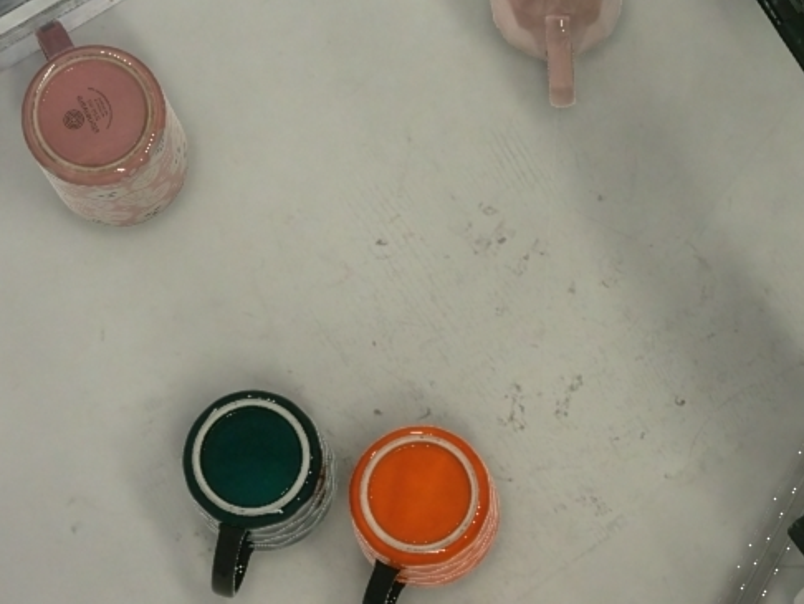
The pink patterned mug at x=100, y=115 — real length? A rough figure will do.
It measures roughly 14cm.

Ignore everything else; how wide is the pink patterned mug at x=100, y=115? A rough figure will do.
I'd say 9cm.

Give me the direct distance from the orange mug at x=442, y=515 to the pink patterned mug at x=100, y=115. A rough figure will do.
Estimated: 31cm.

